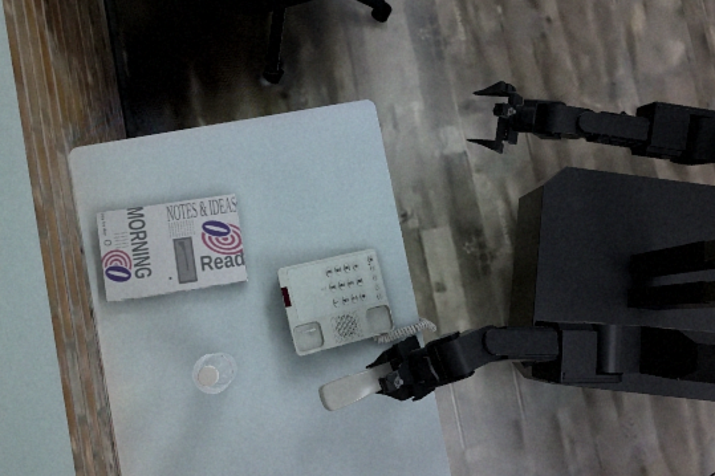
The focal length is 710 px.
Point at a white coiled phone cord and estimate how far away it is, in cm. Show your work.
Position in the image: (398, 333)
Endpoints: (372, 336), (432, 322)
Apparent size = sqrt((432 - 372)**2 + (336 - 322)**2) = 62 px
Real size ~ 11.9 cm
Depth = focal length * real size / apparent size = 710 * 11.9 / 62 = 136.3 cm
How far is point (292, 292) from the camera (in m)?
1.302
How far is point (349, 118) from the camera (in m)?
1.417
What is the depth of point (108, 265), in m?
1.313
